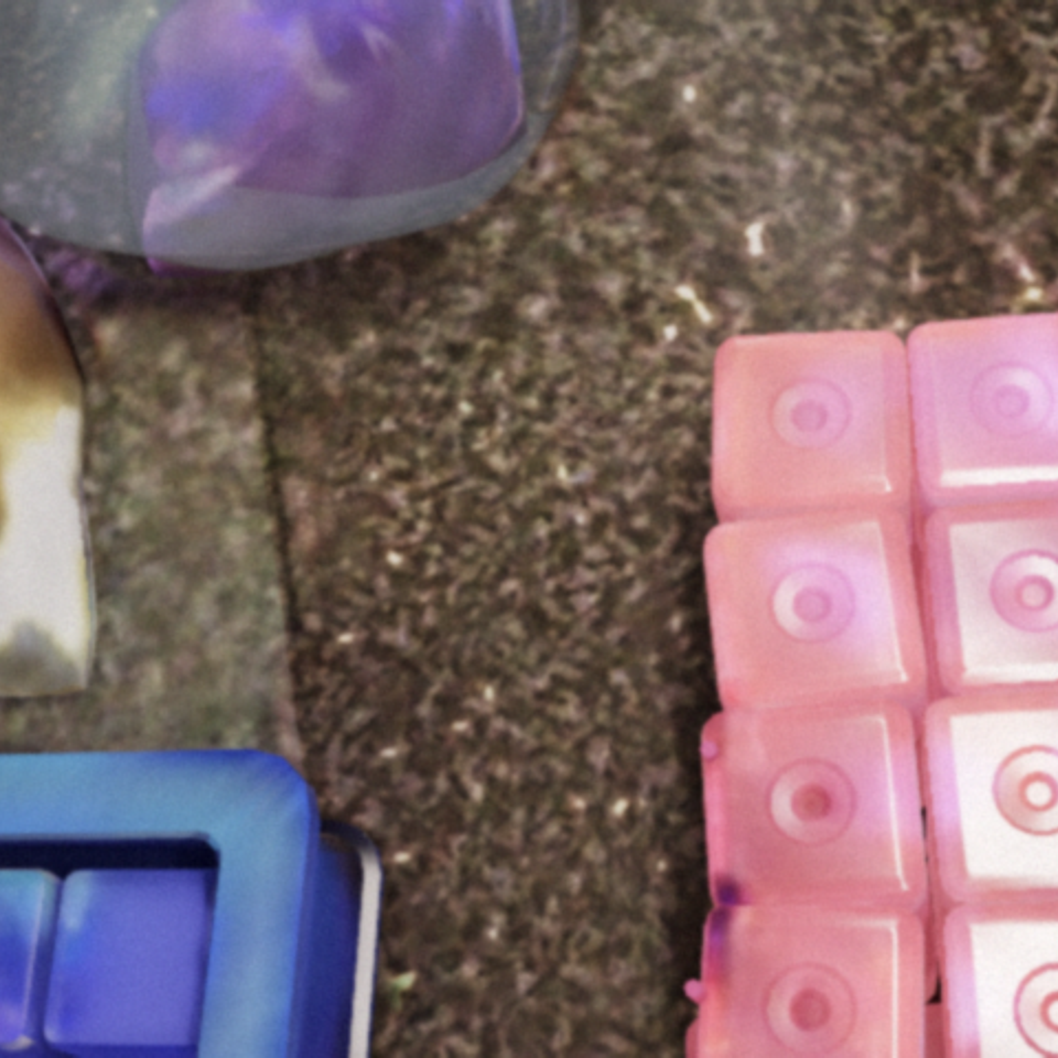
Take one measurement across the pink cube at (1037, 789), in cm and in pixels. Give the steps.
Actual size ≈ 5.5 cm
Endpoints: (1027, 692), (1049, 901)
Apparent size = √((1049 - 1027)² + (901 - 692)²) = 210 px
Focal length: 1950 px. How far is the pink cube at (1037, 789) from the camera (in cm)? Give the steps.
Distance from the camera = focal length · actual size / apparent size = 1950 · 5.5 / 210 = 51.1 cm
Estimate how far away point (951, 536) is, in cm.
53.3
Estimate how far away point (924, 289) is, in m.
0.684
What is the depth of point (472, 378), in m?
0.699
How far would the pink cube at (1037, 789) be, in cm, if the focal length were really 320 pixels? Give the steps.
Distance from the camera = focal length · actual size / apparent size = 320 · 5.5 / 210 = 8.4 cm
